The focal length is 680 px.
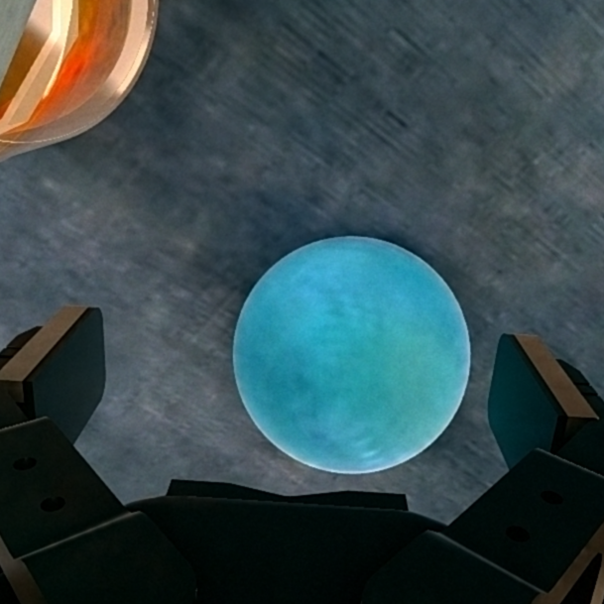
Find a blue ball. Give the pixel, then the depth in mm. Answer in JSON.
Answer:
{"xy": [309, 362], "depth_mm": 149}

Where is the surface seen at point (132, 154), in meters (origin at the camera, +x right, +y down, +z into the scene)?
(-0.048, -0.042, 0.192)

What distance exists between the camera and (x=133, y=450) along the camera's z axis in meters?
0.224

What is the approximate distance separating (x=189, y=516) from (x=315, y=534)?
1.5 centimetres

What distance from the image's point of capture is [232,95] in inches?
7.32

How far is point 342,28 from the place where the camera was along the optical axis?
0.180 m

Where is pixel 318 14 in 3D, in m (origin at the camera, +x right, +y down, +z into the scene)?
(0.004, -0.076, 0.179)

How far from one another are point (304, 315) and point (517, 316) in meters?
0.084

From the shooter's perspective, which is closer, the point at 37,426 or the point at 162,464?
the point at 37,426

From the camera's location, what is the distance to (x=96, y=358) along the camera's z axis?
0.471 feet

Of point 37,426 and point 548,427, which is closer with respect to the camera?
point 37,426

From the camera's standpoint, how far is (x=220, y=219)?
197mm

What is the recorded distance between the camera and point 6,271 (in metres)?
0.204

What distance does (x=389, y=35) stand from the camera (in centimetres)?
18.0

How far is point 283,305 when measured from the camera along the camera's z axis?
0.511ft

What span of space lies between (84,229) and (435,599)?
0.166 meters

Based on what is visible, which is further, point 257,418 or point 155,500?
point 257,418

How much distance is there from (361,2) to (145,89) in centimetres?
6.2
